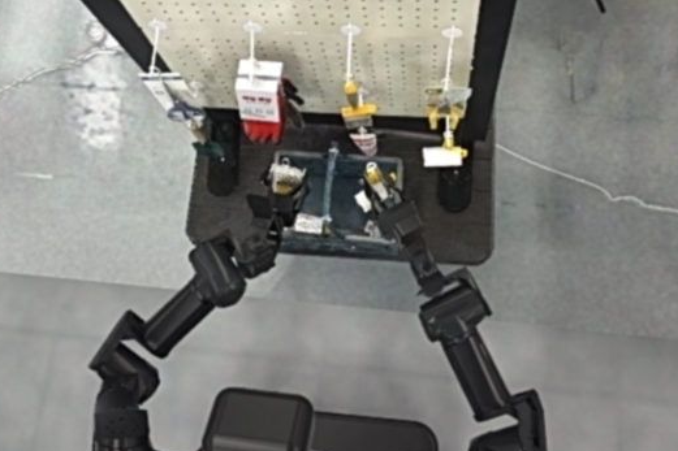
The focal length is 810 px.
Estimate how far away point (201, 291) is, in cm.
156.2
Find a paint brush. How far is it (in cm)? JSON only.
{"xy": [359, 117], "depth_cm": 155.9}
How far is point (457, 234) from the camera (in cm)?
194.2
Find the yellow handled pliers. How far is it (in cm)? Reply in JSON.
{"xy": [444, 102], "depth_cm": 143.3}
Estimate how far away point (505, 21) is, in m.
1.397
